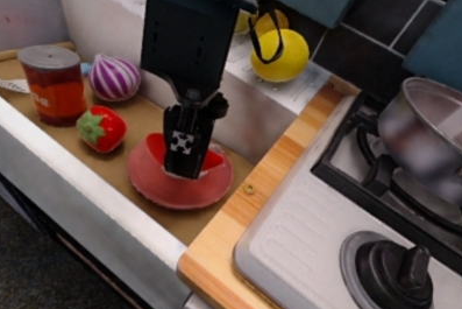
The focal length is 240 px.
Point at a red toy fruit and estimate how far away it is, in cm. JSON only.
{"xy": [106, 126], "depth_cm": 20.9}
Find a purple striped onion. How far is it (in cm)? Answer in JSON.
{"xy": [116, 72], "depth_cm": 25.9}
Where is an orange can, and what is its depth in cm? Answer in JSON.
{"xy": [49, 96], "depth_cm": 21.2}
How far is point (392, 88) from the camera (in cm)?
26.4
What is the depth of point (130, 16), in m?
0.251
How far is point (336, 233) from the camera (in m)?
0.129
